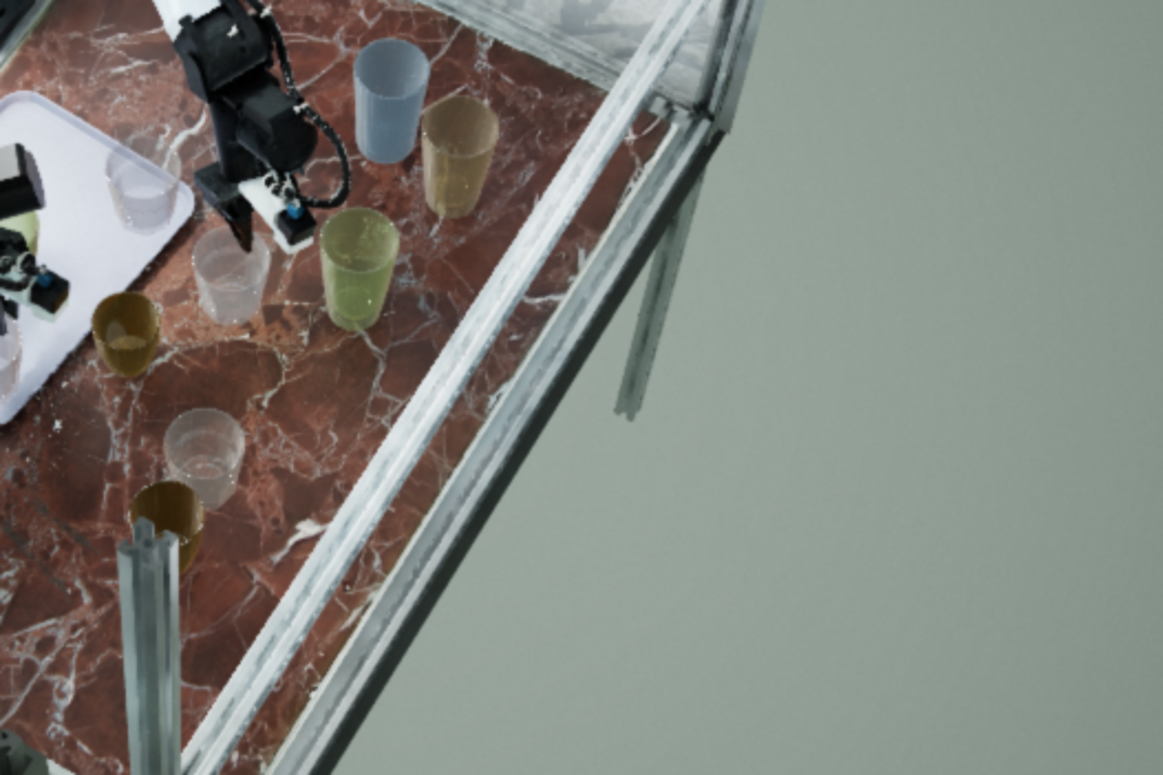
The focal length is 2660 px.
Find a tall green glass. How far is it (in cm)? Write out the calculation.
Location: (360, 259)
Edge pixels: (322, 269), (392, 269)
Apparent size = 392 - 322 = 70 px
Real size ≈ 7.4 cm
Depth = focal length × real size / apparent size = 2660 × 7.4 / 70 = 281.2 cm
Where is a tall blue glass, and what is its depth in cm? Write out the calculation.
Location: (398, 71)
Edge pixels: (355, 100), (423, 100)
Apparent size = 423 - 355 = 68 px
Real size ≈ 7.6 cm
Depth = focal length × real size / apparent size = 2660 × 7.6 / 68 = 297.3 cm
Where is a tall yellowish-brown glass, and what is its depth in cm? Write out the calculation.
Location: (457, 120)
Edge pixels: (424, 156), (491, 156)
Apparent size = 491 - 424 = 67 px
Real size ≈ 7.3 cm
Depth = focal length × real size / apparent size = 2660 × 7.3 / 67 = 289.8 cm
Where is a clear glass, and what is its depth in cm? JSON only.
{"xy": [212, 255], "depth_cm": 289.1}
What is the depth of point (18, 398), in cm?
285.0
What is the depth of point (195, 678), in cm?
269.7
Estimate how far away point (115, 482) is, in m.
2.807
